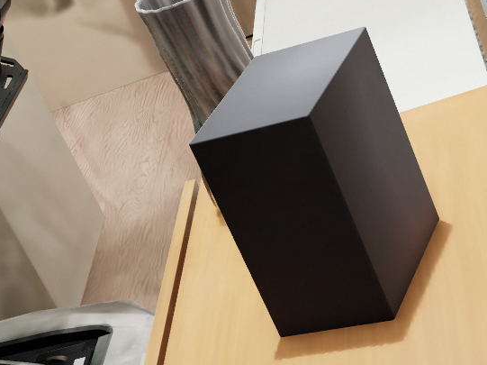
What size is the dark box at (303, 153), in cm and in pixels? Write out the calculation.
Actual span ≈ 22.8 cm
Opposite edges: (265, 54), (369, 323)
Span in the image = √((369 - 265)² + (323 - 54)²) = 288 px
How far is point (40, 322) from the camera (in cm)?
209.9
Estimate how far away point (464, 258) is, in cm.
92.6
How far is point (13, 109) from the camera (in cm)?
257.4
